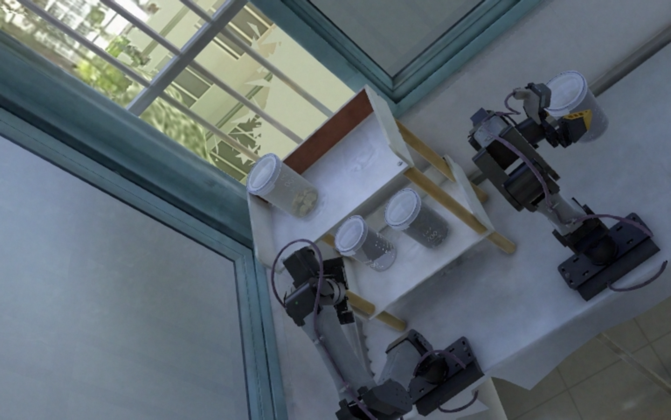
Measured from the camera, the clear jar located at x=602, y=122 is five feet away.
The camera sees pixel x=193, y=222 at a depth of five feet.
Of pixel x=569, y=408 and the teal window located at x=302, y=31, the camera is farther from pixel x=569, y=408.
Checking pixel x=423, y=411 against pixel x=589, y=212, the farther from the camera turns out to be pixel x=423, y=411.
From the lens, pixel x=566, y=372 is about seven feet away.
